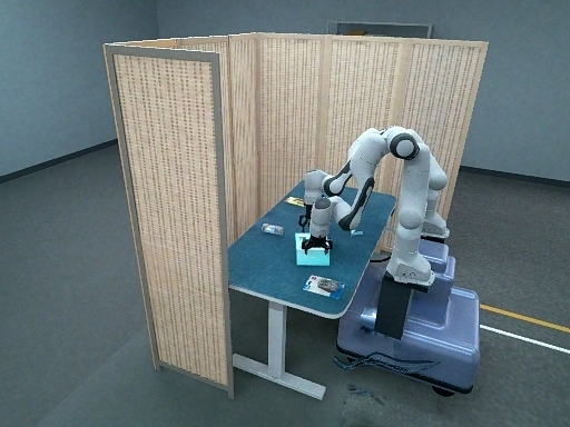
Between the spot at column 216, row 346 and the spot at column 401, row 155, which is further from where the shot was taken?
The spot at column 216, row 346 is further.
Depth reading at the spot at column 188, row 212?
Estimated at 6 feet.
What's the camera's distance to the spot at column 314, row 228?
6 feet, roughly.
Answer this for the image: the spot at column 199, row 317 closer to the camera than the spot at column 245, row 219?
Yes.
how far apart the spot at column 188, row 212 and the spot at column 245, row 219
I get 5 feet.
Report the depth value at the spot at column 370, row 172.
Around 5 feet.
